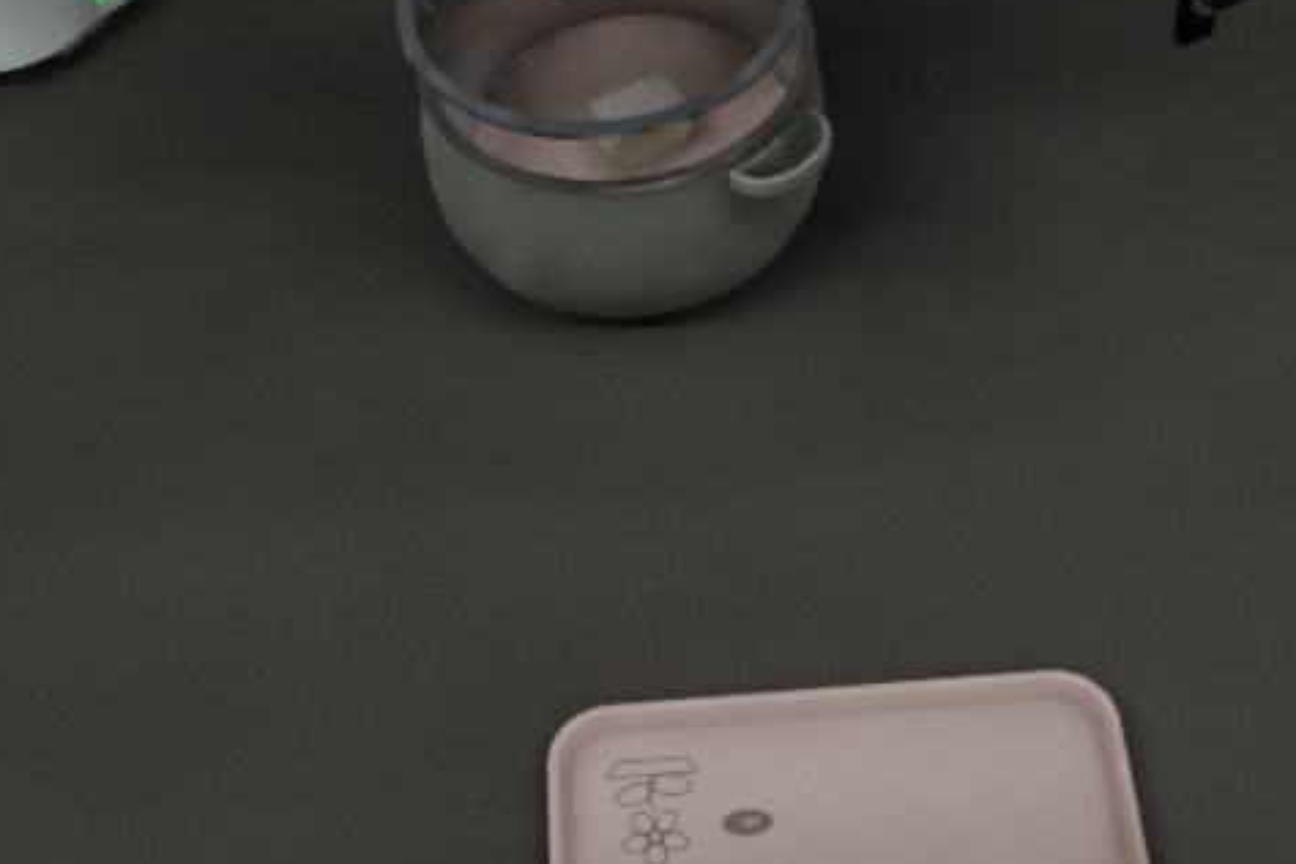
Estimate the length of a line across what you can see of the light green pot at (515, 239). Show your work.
Physical span ~ 24.4 cm
Edge pixels: (443, 211), (831, 140)
Span in the image = sqrt((831 - 443)**2 + (211 - 140)**2) = 394 px
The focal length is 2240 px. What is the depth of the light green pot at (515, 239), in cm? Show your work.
Distance from the camera = focal length * physical span / span in the image = 2240 * 24.4 / 394 = 138.7 cm
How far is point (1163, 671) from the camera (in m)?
1.228
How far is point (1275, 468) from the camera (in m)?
1.309
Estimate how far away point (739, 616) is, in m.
1.268
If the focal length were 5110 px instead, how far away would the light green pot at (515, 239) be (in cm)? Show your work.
Distance from the camera = focal length * physical span / span in the image = 5110 * 24.4 / 394 = 316.5 cm
